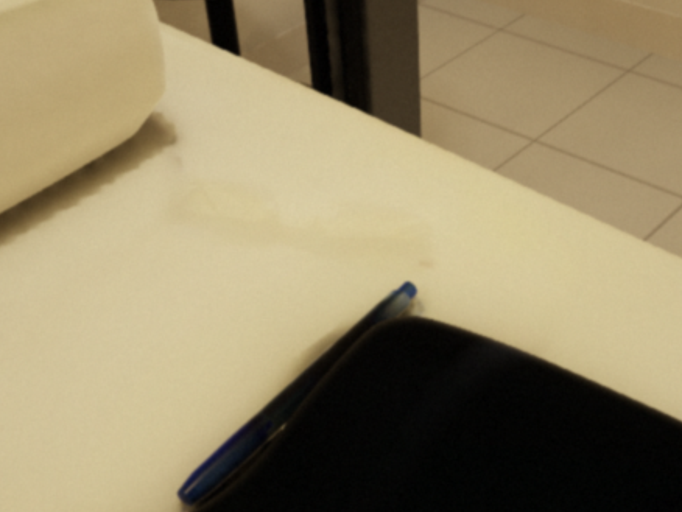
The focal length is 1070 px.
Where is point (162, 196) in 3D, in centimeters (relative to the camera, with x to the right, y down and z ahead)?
(-9.5, -3.1, 57.1)

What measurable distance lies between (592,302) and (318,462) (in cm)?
16.3

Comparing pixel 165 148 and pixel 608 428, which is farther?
pixel 165 148

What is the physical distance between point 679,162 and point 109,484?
1779 millimetres

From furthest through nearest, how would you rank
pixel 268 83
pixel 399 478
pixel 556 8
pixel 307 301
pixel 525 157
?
pixel 556 8, pixel 525 157, pixel 268 83, pixel 307 301, pixel 399 478

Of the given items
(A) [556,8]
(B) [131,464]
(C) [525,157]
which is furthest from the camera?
(A) [556,8]

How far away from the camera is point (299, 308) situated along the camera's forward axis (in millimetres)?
490

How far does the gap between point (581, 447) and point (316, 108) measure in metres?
0.32

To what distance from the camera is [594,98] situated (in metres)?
2.22

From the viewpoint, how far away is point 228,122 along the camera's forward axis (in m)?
0.63

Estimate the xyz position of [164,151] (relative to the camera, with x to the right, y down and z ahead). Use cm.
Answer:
(-10.0, -5.9, 60.7)

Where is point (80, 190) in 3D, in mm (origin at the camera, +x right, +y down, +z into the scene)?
(-141, -35, 581)

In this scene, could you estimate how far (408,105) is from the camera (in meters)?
1.42

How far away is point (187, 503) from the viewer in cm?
39.8

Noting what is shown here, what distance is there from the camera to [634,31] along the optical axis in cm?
236.6

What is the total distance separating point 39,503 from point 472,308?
0.20 m

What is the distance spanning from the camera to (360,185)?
56.6 cm

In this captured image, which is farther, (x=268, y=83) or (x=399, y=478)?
(x=268, y=83)

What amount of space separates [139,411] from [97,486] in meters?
0.04

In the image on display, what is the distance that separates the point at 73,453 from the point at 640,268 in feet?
0.87

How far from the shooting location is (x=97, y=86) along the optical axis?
1.804ft

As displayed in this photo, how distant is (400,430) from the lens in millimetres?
390

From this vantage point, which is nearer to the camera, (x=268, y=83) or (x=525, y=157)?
(x=268, y=83)
